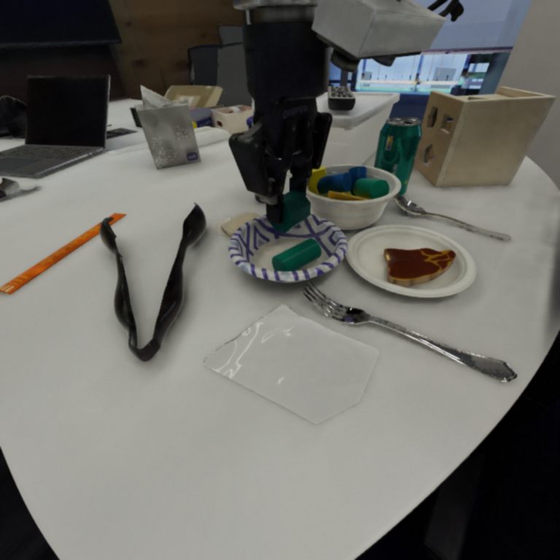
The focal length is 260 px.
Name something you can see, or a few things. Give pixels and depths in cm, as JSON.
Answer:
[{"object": "black laptop", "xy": [59, 106], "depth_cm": 86.5}, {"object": "grey tissue box", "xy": [169, 145], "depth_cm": 65.9}, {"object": "dark green prism block", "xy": [293, 217], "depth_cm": 30.5}, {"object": "wooden shape sorter cube", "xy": [478, 123], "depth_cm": 44.0}]

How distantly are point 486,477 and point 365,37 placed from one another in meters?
1.098

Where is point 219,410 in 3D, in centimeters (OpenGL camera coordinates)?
(-5.0, -10.7, -21.6)

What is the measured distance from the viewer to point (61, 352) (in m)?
0.267

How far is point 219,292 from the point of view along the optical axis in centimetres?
32.2

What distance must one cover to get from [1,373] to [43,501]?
0.144 metres

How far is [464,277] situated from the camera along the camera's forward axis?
296 millimetres

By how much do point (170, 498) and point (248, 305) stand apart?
0.177 m

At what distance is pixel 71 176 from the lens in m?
0.678

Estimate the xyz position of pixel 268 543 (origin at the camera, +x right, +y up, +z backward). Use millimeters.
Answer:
(-7, -157, -157)

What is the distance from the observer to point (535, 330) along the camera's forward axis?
0.259 m

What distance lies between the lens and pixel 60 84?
859 millimetres

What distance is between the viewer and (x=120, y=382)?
23.9cm

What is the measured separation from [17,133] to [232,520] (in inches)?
59.17

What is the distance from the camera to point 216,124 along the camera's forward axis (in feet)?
3.173

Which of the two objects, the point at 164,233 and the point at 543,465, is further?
the point at 543,465

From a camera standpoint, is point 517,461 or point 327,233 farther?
point 517,461
